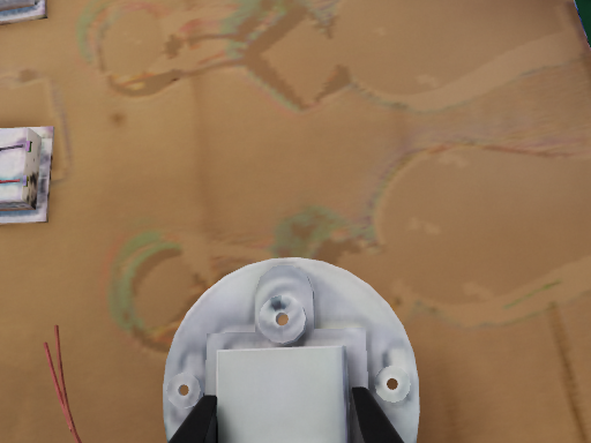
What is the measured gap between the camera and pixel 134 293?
20.4 cm

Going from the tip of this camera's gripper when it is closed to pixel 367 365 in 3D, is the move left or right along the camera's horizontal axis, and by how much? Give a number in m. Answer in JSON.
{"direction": "right", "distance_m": 0.018}

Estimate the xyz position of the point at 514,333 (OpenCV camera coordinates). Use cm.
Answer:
(6.8, 3.5, 19.7)

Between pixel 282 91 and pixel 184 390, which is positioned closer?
pixel 184 390

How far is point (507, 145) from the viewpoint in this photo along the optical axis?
0.213 meters

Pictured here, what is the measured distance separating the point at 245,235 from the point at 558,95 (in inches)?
4.62

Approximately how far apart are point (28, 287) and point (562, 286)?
0.563 feet

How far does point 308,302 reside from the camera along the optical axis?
136mm

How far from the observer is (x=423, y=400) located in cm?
19.3

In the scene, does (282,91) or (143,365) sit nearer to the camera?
(143,365)

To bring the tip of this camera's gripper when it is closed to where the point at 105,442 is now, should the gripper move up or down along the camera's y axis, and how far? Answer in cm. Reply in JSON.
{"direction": "down", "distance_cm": 2.8}

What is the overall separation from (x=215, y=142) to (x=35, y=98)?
6.7 centimetres

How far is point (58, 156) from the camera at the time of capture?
0.713ft

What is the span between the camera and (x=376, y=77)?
0.725 ft

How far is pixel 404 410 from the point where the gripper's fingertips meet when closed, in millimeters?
25

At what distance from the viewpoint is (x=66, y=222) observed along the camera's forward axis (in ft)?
0.693

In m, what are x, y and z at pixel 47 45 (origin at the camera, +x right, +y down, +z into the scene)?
(-0.089, -0.064, 0.229)

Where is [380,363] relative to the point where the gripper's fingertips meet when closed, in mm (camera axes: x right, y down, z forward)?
(20, -9, 7)

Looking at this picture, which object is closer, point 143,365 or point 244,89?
point 143,365

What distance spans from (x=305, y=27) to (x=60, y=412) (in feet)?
0.502

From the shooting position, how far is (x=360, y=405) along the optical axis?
11.4 cm

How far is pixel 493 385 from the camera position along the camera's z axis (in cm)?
19.3

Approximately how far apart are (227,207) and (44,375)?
7.8 cm

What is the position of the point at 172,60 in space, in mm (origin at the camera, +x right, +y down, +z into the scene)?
(-44, -57, 225)

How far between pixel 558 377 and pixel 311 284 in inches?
3.90
